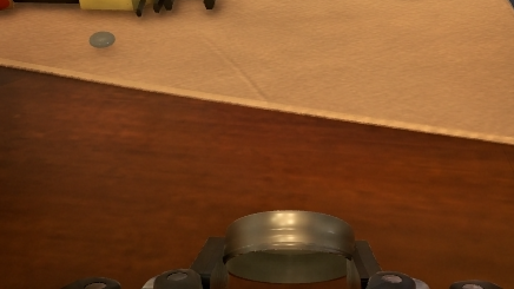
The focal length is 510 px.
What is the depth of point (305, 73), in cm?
36.9
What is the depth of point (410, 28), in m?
0.441
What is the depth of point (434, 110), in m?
0.331
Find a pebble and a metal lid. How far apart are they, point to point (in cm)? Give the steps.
Pebble: pixel (107, 41), depth ≈ 39.0 cm
Metal lid: pixel (314, 258), depth ≈ 18.5 cm
Offset in the image plane ≈ 18.3 cm
Depth offset = 39.0 - 18.5 = 20.5 cm
Total distance = √(offset in the image plane² + depth offset²) = √(18.3² + 20.5²) = 27.5 cm
